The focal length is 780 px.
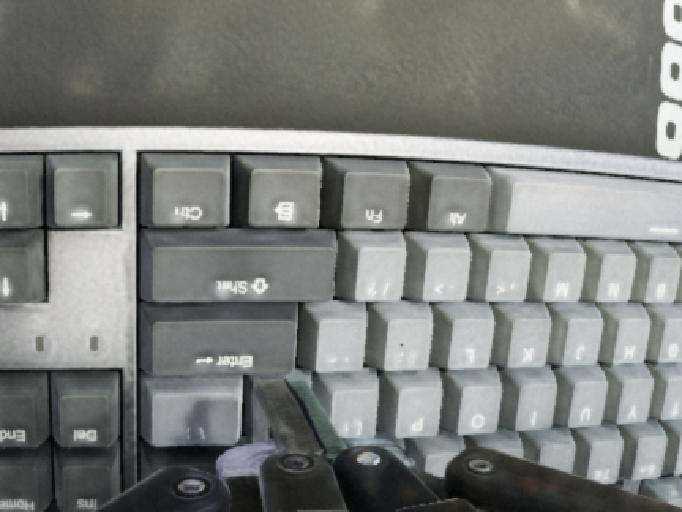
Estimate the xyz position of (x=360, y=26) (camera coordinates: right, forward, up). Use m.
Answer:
(0.007, 0.217, 0.065)

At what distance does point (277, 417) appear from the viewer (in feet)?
0.48

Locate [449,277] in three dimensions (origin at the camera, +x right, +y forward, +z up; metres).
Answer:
(0.029, 0.210, -0.005)

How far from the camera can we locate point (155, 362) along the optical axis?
0.19 m

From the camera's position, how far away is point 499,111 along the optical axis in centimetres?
23.4

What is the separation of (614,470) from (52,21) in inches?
8.40

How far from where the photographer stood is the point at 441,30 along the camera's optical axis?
8.80 inches

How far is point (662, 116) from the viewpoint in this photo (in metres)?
0.25

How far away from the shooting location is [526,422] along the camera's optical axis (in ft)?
0.73

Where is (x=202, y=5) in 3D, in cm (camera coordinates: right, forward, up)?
(-3.5, 20.3, 6.9)

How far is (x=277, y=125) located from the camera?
216 millimetres

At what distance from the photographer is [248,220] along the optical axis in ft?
0.63

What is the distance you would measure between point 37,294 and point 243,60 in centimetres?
8.5

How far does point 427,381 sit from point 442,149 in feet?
0.21

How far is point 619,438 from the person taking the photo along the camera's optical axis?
23.4cm
